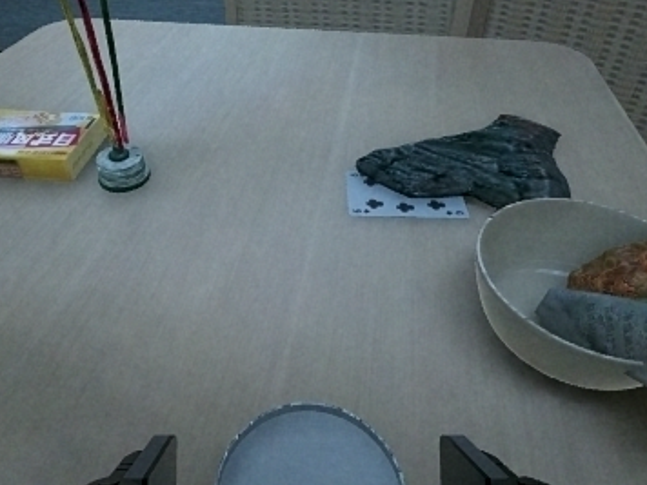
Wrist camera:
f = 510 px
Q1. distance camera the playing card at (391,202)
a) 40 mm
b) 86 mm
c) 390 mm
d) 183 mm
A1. c)

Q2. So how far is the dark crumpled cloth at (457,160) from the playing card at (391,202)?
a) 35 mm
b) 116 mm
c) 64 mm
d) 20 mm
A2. c)

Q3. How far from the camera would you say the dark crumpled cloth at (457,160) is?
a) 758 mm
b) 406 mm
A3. b)

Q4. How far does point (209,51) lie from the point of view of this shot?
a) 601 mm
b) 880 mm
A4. a)

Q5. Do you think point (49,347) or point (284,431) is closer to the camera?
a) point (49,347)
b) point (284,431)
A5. b)

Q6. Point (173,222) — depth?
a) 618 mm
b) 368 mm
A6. b)

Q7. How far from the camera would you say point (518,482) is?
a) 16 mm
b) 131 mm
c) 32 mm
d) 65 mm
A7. b)

